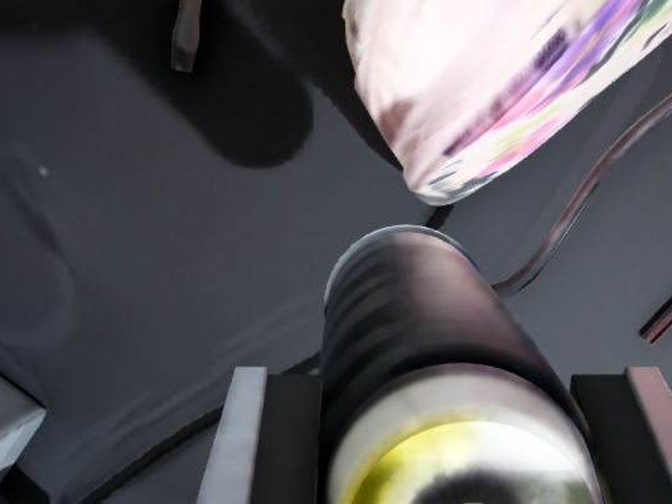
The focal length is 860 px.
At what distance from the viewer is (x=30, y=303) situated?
326 mm

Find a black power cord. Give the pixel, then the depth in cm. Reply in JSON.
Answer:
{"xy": [552, 243], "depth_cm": 25.6}

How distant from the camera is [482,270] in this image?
30.9 centimetres

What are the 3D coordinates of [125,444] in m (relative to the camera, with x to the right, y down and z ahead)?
(-0.080, 0.073, 0.330)

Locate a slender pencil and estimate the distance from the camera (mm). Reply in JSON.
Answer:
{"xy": [653, 333], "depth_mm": 302}

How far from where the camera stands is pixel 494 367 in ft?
0.338

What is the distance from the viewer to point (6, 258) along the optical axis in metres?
0.324

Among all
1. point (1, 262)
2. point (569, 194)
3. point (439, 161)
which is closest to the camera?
point (439, 161)

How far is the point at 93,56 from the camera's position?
31.1 centimetres

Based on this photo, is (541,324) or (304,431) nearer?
(304,431)

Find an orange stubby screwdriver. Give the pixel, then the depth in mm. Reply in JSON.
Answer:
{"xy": [189, 45], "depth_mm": 298}

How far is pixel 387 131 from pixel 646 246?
0.141 meters

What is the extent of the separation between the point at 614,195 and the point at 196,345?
161 mm

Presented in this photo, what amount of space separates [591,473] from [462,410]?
16mm

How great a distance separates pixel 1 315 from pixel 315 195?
0.418 feet

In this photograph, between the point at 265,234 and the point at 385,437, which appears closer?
the point at 385,437

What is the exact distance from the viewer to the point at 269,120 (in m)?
0.309

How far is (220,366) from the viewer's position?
0.322 metres

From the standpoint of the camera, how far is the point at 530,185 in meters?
0.304

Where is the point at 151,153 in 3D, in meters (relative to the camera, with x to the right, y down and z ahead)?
(-0.067, -0.036, 0.314)
